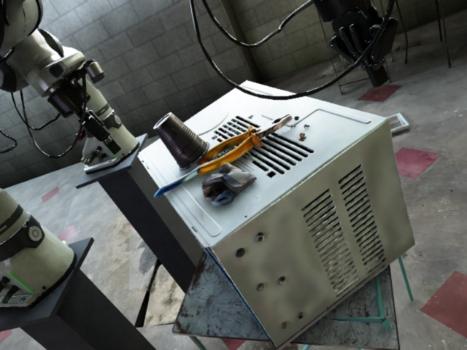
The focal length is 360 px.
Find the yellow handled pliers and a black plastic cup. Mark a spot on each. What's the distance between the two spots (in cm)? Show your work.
Yellow handled pliers: at (248, 140), depth: about 64.2 cm
Black plastic cup: at (193, 146), depth: about 67.3 cm
Difference across the image: about 10.2 cm
Depth difference = 67.3 - 64.2 = 3.1 cm
Distance = sqrt(difference across the image^2 + depth difference^2) = sqrt(10.2^2 + 3.1^2) = 10.7 cm
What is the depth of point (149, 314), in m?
2.043
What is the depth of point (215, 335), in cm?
75.8
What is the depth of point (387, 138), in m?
0.566
